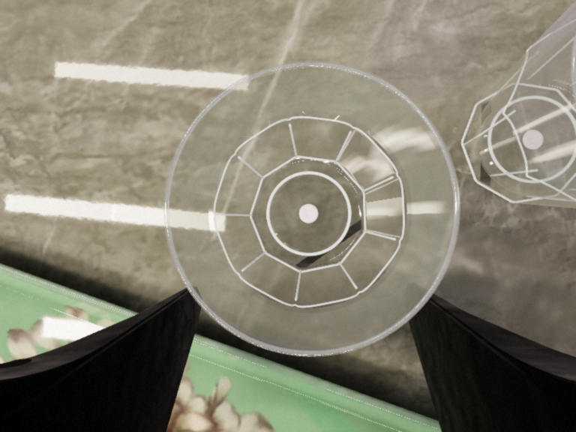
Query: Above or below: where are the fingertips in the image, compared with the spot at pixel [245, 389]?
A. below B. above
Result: B
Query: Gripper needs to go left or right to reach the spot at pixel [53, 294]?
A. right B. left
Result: B
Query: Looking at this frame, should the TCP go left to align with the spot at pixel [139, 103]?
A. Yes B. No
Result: A
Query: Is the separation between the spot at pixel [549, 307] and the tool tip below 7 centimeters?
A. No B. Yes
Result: A
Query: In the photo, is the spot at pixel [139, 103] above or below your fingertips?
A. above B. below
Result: A
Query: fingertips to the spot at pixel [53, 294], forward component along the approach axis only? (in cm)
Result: 1.4 centimeters
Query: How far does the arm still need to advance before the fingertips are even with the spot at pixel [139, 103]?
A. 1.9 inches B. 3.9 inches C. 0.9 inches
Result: B
